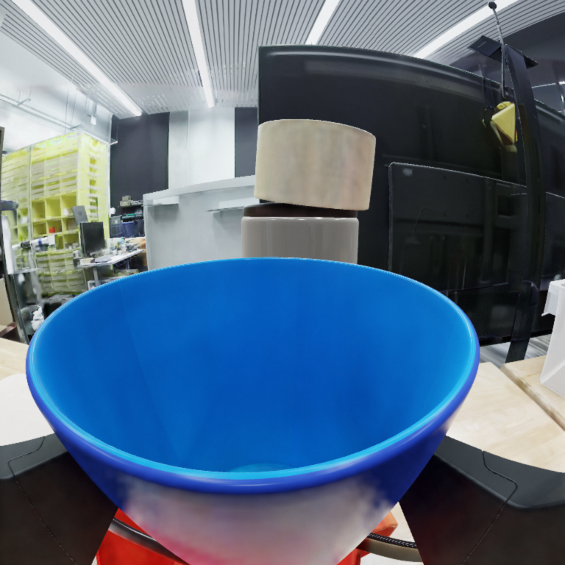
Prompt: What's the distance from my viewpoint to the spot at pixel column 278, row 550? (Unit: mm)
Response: The scene depth at the spot at pixel column 278, row 550 is 20 mm.

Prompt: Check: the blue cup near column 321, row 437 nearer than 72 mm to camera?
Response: No

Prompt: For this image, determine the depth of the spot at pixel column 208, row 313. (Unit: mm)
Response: Relative to the camera, the spot at pixel column 208, row 313 sits at a depth of 89 mm.

